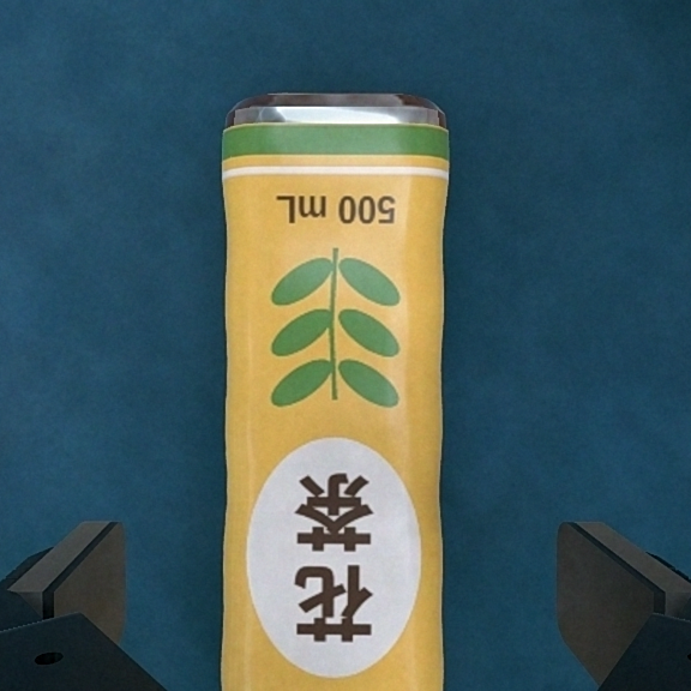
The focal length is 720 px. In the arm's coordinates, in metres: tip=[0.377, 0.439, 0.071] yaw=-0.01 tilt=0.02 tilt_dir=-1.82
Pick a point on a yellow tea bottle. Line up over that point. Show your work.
Yellow tea bottle: at (324, 275)
Spot straight below the gripper: (334, 514)
Offset right in the picture ≈ -0.002 m
Offset up in the picture ≈ 0.057 m
Picture right, in the arm's axes = (cos(yaw), sin(yaw)) = (cos(-0.01), sin(-0.01)) = (1.000, -0.010)
Picture up, in the arm's axes = (-sin(yaw), cos(yaw)) = (0.010, 1.000)
Move = offset right * picture right + offset up * picture up = -0.002 * (1.000, -0.010) + 0.057 * (0.010, 1.000) = (-0.001, 0.057) m
New position = tip + move = (0.377, 0.439) + (-0.001, 0.057) = (0.376, 0.496) m
Distance to move = sqrt((-0.001)^2 + 0.057^2) = 0.057 m
Lined up to begin with (within 0.02 m)? 0.057 >= 0.02, so no
